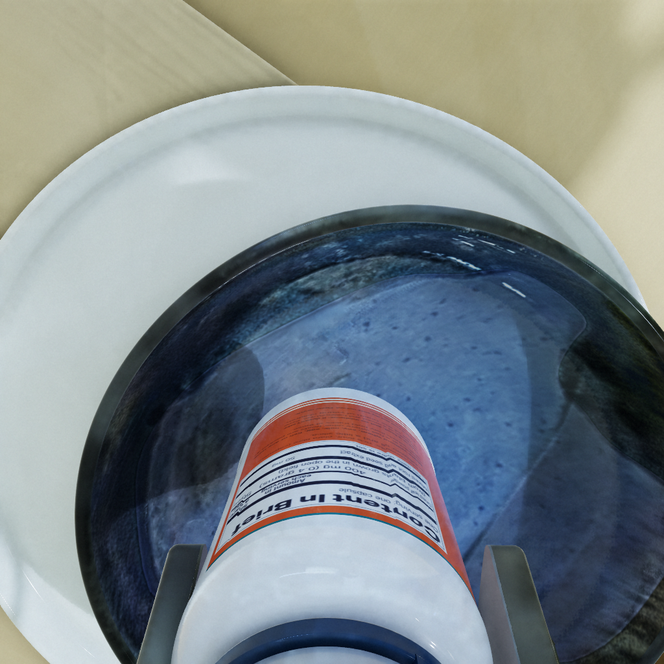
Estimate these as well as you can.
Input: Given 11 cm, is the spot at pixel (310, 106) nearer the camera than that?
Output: no
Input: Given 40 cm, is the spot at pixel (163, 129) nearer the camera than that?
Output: yes
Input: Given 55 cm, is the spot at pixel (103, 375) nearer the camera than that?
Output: yes
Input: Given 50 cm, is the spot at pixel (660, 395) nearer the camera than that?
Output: yes
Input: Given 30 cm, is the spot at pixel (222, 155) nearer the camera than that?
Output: yes
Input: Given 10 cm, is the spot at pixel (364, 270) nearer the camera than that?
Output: no
